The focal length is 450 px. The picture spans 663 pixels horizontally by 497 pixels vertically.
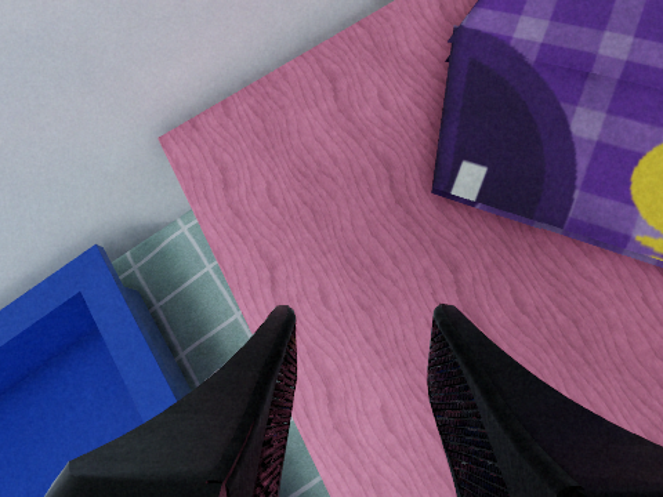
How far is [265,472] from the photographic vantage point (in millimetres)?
80

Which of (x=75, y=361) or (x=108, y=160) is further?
(x=75, y=361)

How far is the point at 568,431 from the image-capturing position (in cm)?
6.7

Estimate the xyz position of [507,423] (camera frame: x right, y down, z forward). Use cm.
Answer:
(2.7, 2.7, 7.0)

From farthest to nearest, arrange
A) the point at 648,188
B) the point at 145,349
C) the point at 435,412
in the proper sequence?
1. the point at 145,349
2. the point at 648,188
3. the point at 435,412

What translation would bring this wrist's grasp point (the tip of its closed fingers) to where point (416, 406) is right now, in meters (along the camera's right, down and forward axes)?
(0.030, 0.049, 0.084)

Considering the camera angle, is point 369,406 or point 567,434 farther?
point 369,406

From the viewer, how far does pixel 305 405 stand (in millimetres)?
215

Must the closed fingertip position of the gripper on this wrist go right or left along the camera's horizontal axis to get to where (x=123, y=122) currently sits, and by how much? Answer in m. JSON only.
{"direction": "left", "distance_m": 0.127}

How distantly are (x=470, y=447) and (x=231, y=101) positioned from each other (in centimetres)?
23.6

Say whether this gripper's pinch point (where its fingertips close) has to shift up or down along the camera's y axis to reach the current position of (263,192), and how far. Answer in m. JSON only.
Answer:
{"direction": "up", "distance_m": 0.054}

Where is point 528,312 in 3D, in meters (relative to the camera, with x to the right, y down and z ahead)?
(0.091, 0.030, 0.212)

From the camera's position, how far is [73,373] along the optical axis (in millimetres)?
325

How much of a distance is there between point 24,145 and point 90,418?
0.629ft

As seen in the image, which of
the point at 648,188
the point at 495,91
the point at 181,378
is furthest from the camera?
the point at 181,378

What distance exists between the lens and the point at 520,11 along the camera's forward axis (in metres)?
0.236

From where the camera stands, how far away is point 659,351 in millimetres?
199

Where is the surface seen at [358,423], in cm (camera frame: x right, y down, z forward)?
(1.2, 8.1, 20.9)

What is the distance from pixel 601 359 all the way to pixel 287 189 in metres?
0.171

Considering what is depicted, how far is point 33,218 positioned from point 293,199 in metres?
0.166

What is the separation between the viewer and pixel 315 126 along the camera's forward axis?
25.5 centimetres

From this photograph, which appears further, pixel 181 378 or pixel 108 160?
pixel 181 378

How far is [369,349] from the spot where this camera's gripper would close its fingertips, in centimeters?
9.8

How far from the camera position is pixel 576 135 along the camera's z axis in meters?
0.219

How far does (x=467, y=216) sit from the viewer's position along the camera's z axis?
0.228 metres

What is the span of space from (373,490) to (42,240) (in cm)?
25.6

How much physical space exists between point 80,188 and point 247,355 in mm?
238
